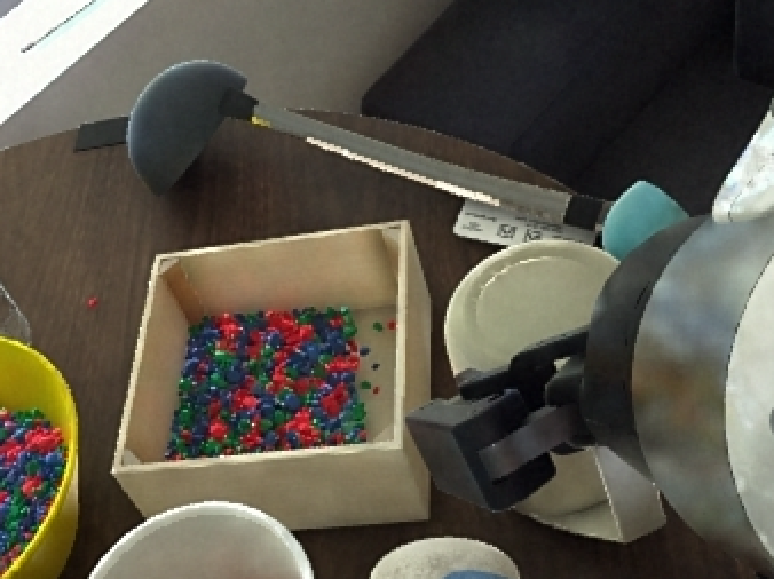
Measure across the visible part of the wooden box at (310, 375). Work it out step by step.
Real span ≈ 14.2 cm
Opposite edges: (130, 375), (430, 375)
Span in pixels = 430 - 130 = 300 px
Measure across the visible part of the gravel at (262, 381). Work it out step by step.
Real span ≈ 9.0 cm
Opposite edges: (181, 389), (354, 374)
Span in pixels = √((354 - 181)² + (389 - 374)²) = 174 px
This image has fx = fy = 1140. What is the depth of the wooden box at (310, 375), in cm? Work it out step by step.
Depth = focal length × real span / span in pixels = 1140 × 14.2 / 300 = 54.0 cm
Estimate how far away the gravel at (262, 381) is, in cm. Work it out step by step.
Depth = focal length × real span / span in pixels = 1140 × 9.0 / 174 = 59.0 cm
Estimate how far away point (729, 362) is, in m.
0.194
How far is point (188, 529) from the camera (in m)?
0.422
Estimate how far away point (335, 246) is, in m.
0.562
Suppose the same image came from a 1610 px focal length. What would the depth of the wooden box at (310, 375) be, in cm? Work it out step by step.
Depth = focal length × real span / span in pixels = 1610 × 14.2 / 300 = 76.2 cm
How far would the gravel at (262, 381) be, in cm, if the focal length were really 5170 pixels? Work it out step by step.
Depth = focal length × real span / span in pixels = 5170 × 9.0 / 174 = 267.4 cm
